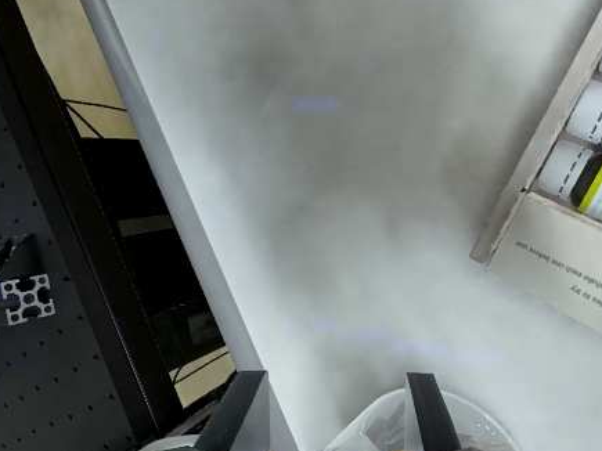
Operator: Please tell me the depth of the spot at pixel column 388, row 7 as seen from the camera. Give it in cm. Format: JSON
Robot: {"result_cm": 23.0}
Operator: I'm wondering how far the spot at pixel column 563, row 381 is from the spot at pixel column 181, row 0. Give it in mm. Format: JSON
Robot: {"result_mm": 304}
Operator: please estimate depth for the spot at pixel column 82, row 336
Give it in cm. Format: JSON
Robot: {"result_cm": 35.3}
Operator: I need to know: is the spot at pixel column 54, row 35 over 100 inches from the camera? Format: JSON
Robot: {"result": false}
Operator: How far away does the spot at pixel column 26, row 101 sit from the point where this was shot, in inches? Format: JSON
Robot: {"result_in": 15.2}
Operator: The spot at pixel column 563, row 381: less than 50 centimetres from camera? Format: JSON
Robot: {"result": true}
